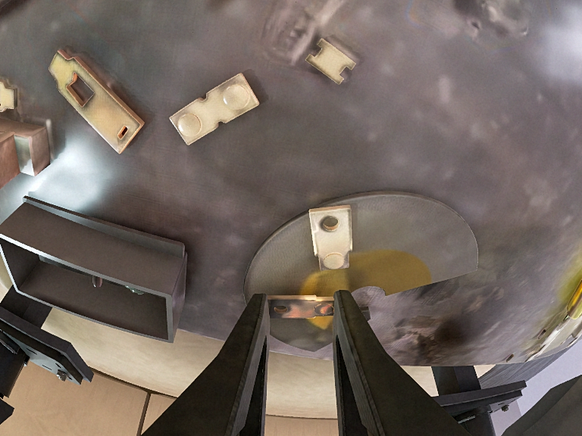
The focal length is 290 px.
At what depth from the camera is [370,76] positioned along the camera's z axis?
6.5 centimetres

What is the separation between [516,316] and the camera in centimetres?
13.4

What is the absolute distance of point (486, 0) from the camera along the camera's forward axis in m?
0.05

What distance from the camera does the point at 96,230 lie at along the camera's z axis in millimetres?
91

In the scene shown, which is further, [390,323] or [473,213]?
[390,323]

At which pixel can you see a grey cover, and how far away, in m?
[111, 257], 0.085 m

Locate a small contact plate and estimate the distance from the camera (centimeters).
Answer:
(241,97), 6.6 centimeters

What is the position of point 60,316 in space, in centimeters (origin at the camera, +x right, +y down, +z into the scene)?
(-36.2, 15.4, 32.7)

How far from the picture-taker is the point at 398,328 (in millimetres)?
132

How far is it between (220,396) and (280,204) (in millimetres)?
57

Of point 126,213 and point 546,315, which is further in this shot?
point 546,315

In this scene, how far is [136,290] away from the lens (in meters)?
0.10

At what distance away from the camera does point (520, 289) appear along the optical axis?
117 mm

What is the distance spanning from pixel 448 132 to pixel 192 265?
3.96 inches

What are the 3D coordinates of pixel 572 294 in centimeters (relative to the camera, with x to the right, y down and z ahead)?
(20.1, 5.5, 12.7)

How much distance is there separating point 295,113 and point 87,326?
1.524ft

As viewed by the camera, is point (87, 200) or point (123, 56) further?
point (87, 200)

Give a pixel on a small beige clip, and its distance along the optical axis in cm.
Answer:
[328, 62], 6.1 cm

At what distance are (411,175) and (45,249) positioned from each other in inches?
4.93

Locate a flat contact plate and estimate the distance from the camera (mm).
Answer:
(116, 116), 67 mm

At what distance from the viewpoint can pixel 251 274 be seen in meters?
0.10
